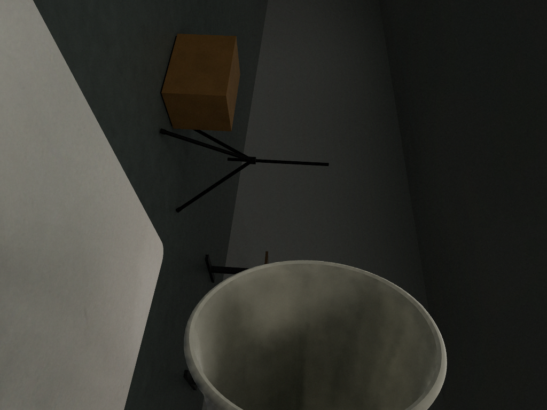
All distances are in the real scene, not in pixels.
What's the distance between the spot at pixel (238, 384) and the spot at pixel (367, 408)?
approximately 5.3 cm
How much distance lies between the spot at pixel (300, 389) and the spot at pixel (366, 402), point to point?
approximately 3.1 cm
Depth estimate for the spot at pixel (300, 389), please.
approximately 18.7 cm
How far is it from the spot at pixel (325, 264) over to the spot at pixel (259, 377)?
approximately 5.8 cm
